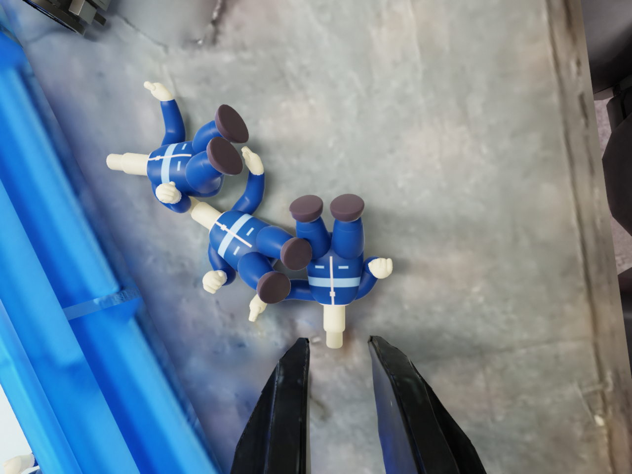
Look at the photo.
**Question:** Give me the depth of the blue figurine @ (352, 277).
**Answer:** The camera is 108 millimetres from the blue figurine @ (352, 277).

**Question:** Between the spot at pixel (45, 348) and the blue figurine @ (352, 277), how far is it?
**Answer:** 95 millimetres

**Question:** The spot at pixel (165, 441): less than 270 millimetres from camera? Write 1 for yes and 0 for no.
**Answer:** 1

**Question:** The spot at pixel (76, 195): more than 65 millimetres from the lens or not? Write 1 for yes and 0 for no.
**Answer:** 1

**Question:** Depth ordering question: the spot at pixel (39, 129) in front of the spot at pixel (45, 348) relative to the camera? Write 1 for yes and 0 for no.
**Answer:** 0

